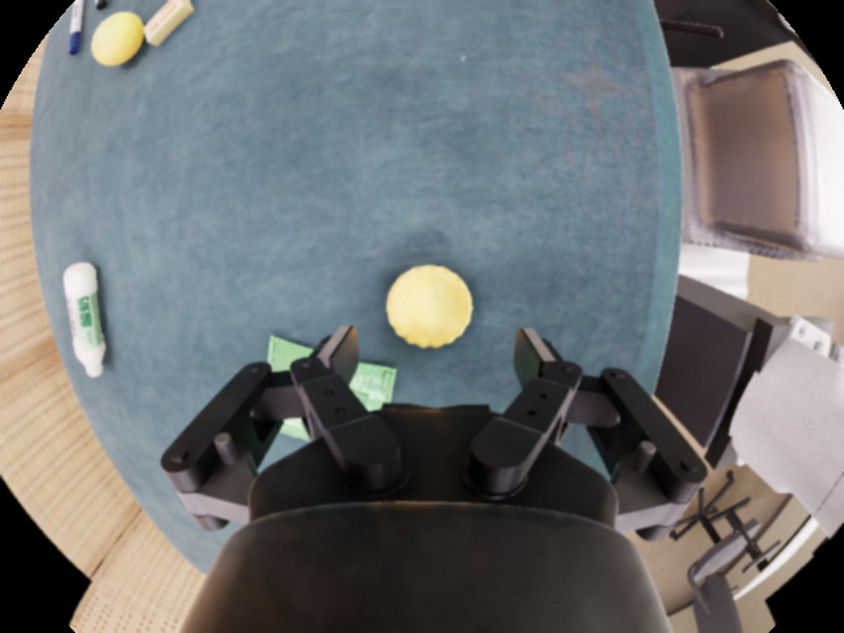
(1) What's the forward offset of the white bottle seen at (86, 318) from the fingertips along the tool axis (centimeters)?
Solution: About 2 centimeters along the axis.
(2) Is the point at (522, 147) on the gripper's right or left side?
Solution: Right for the point at (522, 147).
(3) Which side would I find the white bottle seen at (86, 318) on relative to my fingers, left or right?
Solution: That's left.
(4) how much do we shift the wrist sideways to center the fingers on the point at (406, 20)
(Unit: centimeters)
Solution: 2 centimeters to the left.
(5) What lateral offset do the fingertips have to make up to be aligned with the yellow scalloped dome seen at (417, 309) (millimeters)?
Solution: 12 millimeters to the left or so.
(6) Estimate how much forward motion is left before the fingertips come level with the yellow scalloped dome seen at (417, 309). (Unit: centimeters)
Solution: 4 centimeters or so.
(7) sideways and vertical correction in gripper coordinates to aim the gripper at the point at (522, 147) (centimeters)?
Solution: It's 5 centimeters to the right and 10 centimeters up in the gripper's frame.
